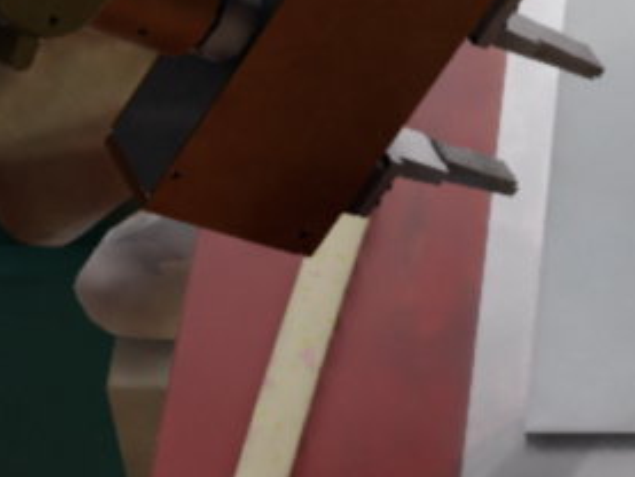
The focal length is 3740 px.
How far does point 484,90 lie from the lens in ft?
5.341

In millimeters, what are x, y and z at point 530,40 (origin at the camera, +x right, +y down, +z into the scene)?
(81, -75, 1421)

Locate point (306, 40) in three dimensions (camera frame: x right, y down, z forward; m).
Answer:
(-0.004, -0.072, 1.364)

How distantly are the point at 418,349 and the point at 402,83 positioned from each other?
0.163 metres

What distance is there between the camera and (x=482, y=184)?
1467 mm

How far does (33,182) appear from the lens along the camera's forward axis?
2.145 meters

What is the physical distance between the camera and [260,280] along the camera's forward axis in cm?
156.1

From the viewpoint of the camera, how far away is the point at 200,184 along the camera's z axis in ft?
4.559

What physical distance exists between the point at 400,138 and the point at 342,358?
0.388 feet

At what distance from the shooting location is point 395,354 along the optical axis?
59.95 inches

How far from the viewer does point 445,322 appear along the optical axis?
5.027ft

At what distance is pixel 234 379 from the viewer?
1.523 meters

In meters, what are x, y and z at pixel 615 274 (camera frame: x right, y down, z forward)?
(0.123, 0.015, 1.535)

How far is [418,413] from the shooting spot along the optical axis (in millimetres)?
1498
